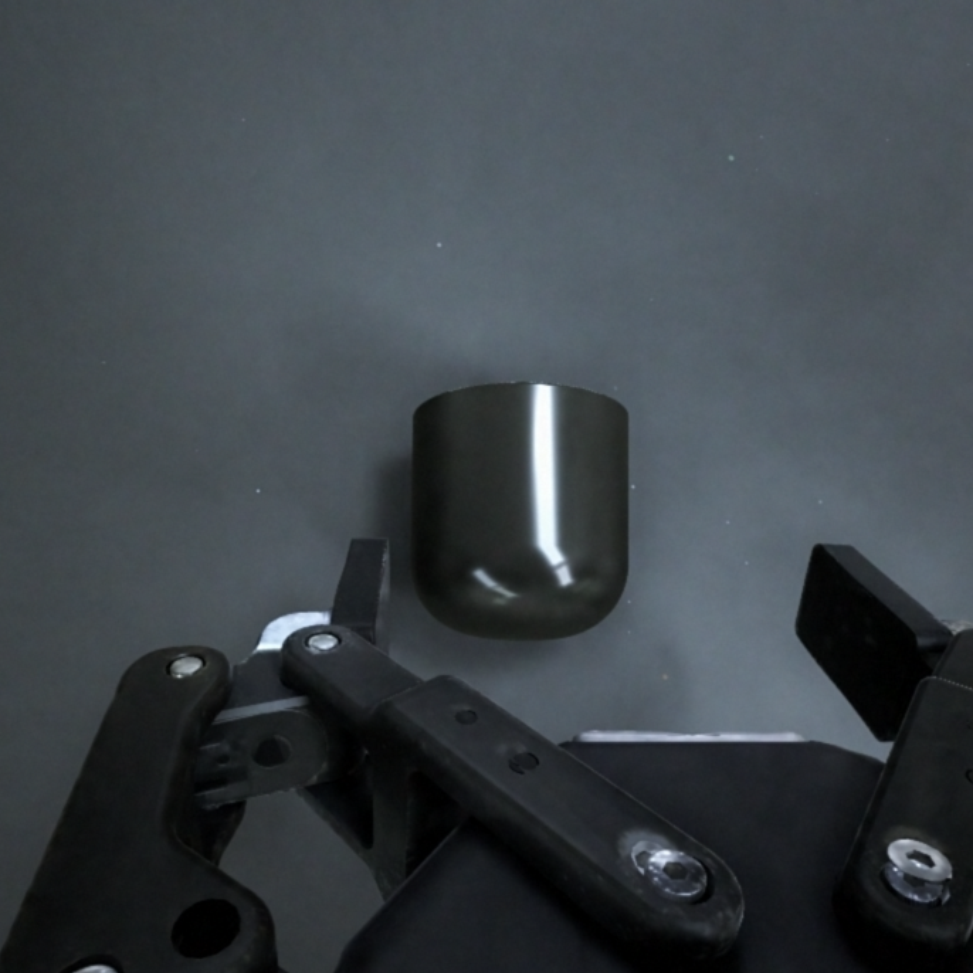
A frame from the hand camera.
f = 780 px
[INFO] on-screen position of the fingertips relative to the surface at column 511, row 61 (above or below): below
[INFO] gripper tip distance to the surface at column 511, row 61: 16.3 centimeters
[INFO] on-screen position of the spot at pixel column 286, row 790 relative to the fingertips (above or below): below
